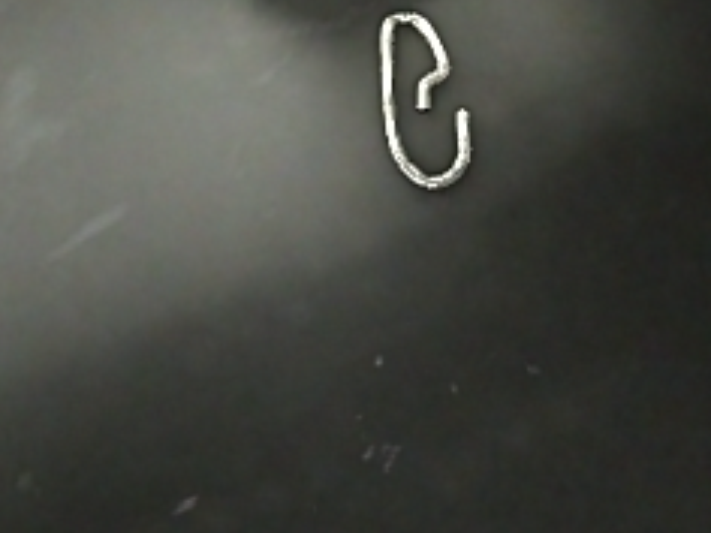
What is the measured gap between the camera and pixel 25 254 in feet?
2.152

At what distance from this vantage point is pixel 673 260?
2.101ft

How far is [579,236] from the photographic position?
0.647 m

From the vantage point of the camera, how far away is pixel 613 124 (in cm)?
66.7

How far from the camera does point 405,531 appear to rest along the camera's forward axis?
0.604 metres
